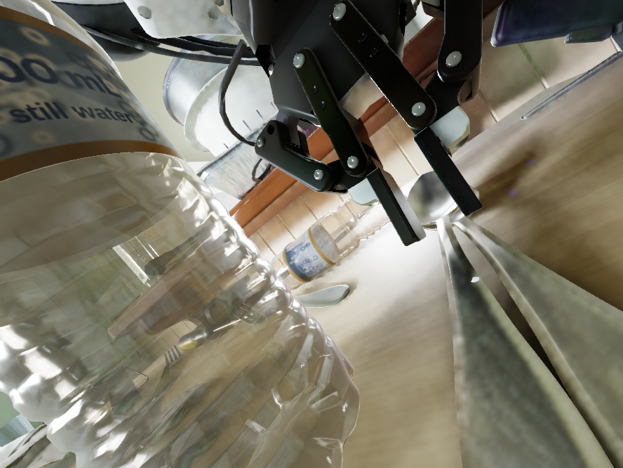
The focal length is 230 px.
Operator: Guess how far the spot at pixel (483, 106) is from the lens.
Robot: 38.4 cm
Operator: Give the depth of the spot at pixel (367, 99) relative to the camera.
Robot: 11.4 cm
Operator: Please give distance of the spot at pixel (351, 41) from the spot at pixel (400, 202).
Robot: 7.2 cm
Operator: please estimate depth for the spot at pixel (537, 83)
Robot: 34.9 cm
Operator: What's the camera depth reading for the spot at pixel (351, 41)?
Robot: 9.5 cm
